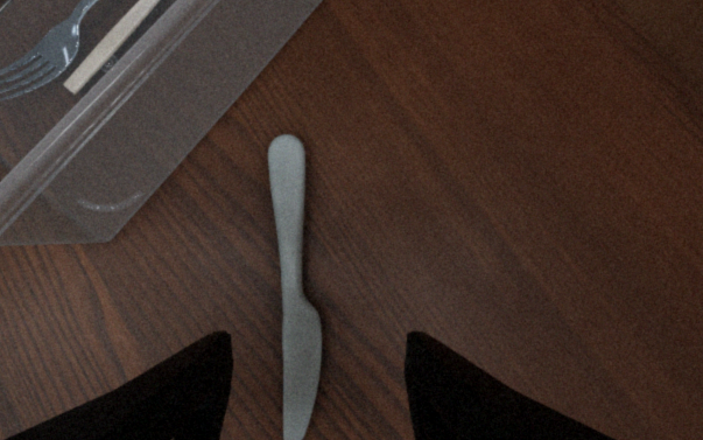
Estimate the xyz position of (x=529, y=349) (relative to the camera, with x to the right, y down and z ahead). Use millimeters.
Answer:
(101, 74, 213)

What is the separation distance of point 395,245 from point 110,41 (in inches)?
8.43

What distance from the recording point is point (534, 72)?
0.771ft

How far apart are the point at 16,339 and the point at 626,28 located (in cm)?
42.1

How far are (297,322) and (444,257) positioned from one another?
94 millimetres

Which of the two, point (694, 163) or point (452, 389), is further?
point (694, 163)

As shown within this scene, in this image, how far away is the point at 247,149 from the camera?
8.28 inches

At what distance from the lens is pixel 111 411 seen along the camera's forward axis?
0.047m

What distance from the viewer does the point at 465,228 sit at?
0.218m

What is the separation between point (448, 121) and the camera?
0.225m

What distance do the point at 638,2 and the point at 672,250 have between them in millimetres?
158

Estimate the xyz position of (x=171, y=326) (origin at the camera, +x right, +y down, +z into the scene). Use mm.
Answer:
(-103, 60, 194)

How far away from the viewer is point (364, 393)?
200 mm

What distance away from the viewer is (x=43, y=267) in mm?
190

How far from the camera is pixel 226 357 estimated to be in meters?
0.085

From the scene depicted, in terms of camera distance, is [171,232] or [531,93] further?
[531,93]

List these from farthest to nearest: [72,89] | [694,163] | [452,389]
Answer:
1. [694,163]
2. [72,89]
3. [452,389]
